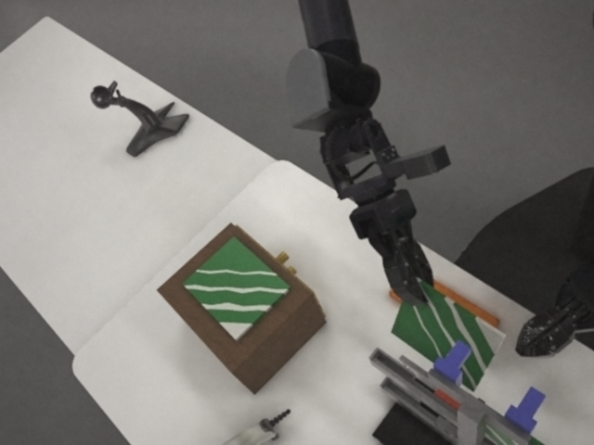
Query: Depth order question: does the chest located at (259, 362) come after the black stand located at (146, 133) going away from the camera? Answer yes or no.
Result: No.
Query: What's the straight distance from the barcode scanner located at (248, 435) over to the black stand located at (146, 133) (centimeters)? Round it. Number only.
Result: 82
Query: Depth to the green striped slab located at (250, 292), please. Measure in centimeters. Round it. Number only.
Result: 94
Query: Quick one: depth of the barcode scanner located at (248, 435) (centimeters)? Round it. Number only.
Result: 89
